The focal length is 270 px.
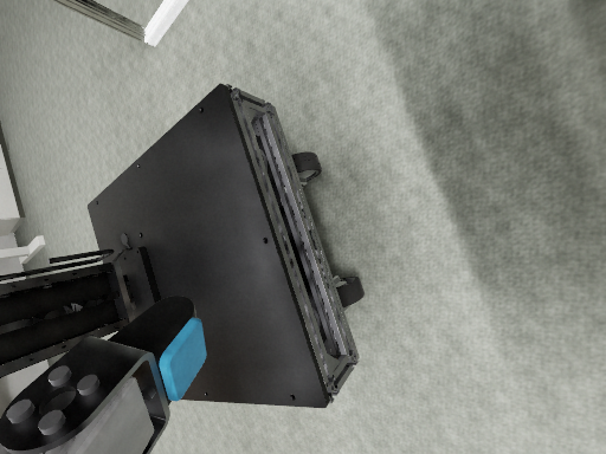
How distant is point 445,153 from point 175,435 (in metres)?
1.668

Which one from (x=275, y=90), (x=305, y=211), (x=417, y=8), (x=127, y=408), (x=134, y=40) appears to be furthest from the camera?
(x=134, y=40)

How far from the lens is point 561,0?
47.3 centimetres

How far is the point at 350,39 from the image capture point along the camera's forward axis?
0.668 m

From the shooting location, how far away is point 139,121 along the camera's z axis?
3.862ft

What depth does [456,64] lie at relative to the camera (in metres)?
0.562

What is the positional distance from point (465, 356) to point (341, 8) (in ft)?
2.904

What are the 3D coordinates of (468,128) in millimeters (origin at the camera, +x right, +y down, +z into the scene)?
(345, -207, 564)

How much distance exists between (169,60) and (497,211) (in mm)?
1187

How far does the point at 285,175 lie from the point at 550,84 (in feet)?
1.678

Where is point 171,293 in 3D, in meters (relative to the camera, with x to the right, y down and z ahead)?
(-0.273, 0.138, 0.557)

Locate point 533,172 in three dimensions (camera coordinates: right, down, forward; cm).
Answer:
(44.3, -10.6, 51.8)

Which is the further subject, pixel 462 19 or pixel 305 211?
pixel 462 19

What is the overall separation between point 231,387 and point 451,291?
506mm

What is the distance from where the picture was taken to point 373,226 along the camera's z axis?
0.692 meters

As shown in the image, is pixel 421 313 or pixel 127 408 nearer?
pixel 127 408

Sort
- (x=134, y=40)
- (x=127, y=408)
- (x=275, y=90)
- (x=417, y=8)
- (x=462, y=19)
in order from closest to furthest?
(x=127, y=408) < (x=462, y=19) < (x=417, y=8) < (x=275, y=90) < (x=134, y=40)

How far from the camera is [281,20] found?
76.3cm

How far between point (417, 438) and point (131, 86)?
1.627m

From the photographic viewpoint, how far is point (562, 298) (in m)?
0.517

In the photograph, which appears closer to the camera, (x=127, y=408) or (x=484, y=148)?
(x=127, y=408)

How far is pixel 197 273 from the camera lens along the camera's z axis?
0.505m

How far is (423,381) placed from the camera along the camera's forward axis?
67.0 cm
